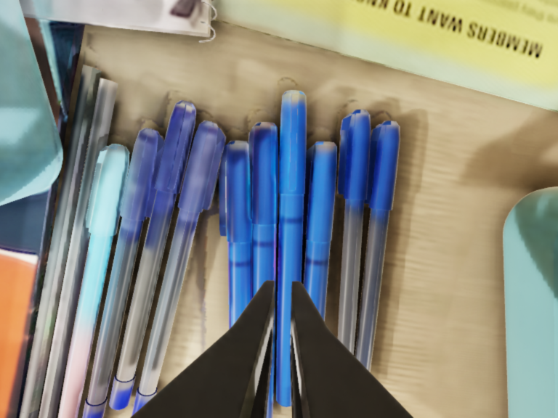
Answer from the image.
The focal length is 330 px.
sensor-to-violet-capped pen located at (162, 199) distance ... 0.154 metres.
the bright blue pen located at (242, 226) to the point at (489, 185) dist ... 0.127 metres.
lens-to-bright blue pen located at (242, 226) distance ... 0.154 metres.
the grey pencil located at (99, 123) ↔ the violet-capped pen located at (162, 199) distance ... 0.044 metres.
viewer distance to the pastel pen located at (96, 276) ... 0.159 metres.
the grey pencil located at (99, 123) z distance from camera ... 0.153 metres.
